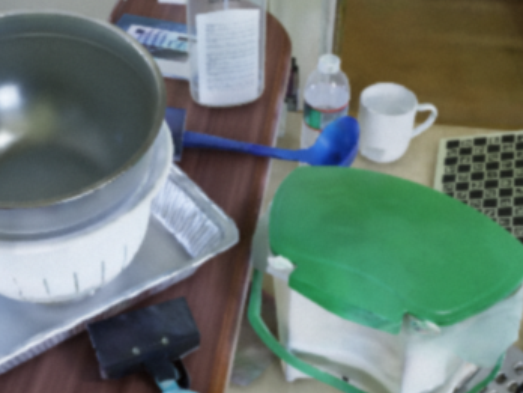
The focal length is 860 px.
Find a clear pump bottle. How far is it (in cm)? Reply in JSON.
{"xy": [238, 44], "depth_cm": 107.4}
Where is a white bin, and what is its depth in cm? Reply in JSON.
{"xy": [373, 259], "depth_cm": 83.5}
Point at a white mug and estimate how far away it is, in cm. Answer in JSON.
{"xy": [393, 100], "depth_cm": 129.6}
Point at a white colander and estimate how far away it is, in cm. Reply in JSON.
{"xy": [63, 268], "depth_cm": 80.7}
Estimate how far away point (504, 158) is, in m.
1.247
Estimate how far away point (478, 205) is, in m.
1.193
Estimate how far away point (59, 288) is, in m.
0.827
